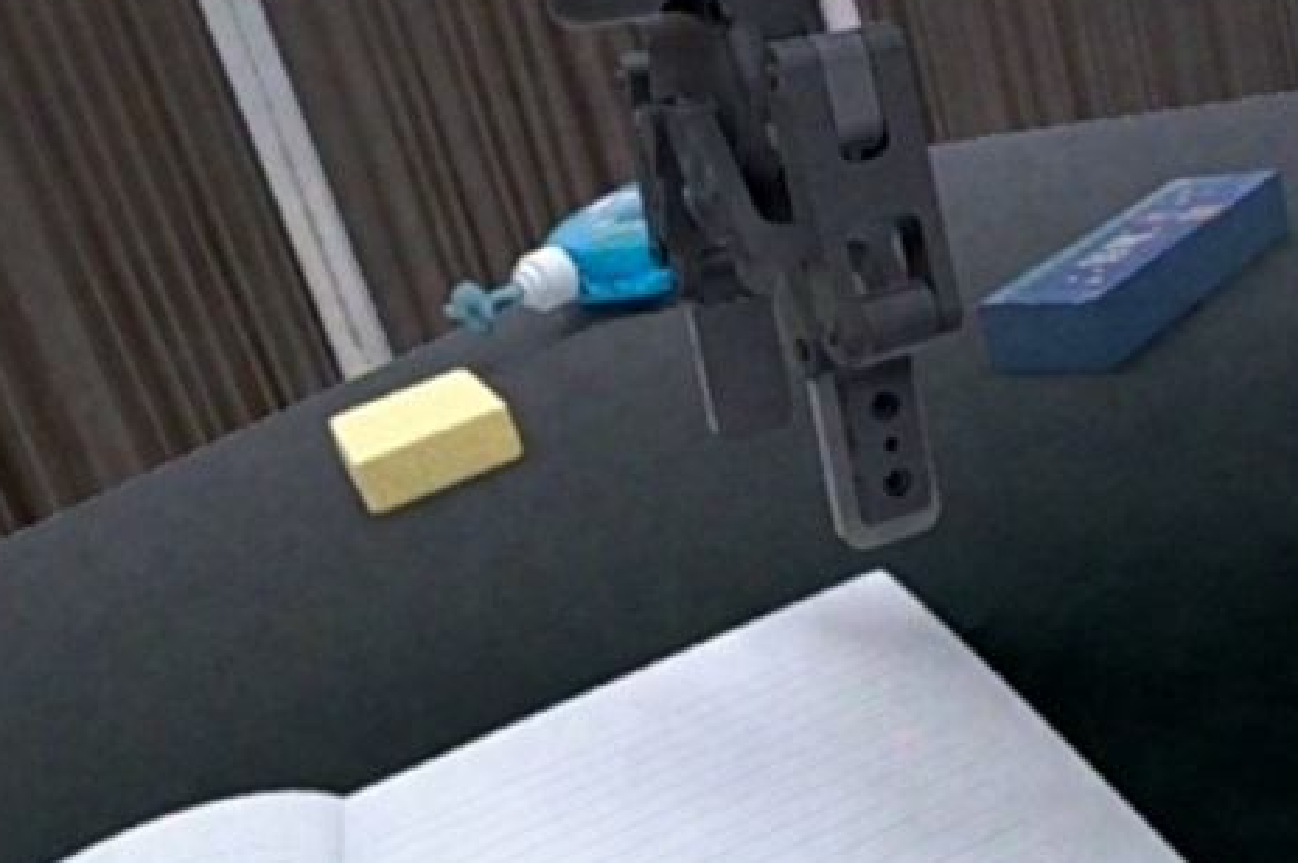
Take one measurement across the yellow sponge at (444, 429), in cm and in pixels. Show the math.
Actual size ≈ 7.0 cm
Edge pixels: (347, 468), (504, 406)
Apparent size = √((504 − 347)² + (468 − 406)²) = 169 px
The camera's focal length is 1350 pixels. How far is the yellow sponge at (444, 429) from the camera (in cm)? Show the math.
Distance from the camera = focal length × actual size ÷ apparent size = 1350 × 7.0 ÷ 169 = 55.9 cm
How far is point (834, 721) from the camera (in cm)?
31.6
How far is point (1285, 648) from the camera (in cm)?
30.0
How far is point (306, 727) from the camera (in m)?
0.393
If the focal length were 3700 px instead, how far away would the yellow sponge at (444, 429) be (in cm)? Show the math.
Distance from the camera = focal length × actual size ÷ apparent size = 3700 × 7.0 ÷ 169 = 153.3 cm
